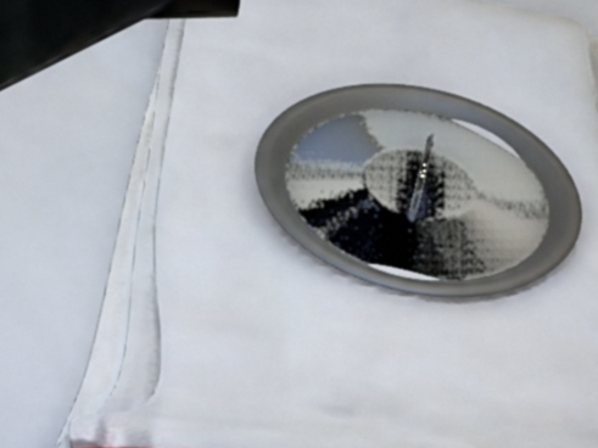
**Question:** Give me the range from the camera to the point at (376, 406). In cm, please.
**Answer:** roughly 84.2 cm

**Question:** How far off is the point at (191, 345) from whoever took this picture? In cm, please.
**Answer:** roughly 85.7 cm

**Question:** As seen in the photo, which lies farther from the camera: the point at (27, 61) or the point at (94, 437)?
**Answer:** the point at (94, 437)

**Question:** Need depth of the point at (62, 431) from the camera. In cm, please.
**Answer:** roughly 83.3 cm

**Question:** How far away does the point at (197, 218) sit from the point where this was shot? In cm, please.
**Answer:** roughly 90.1 cm

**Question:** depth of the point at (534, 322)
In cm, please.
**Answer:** roughly 88.6 cm

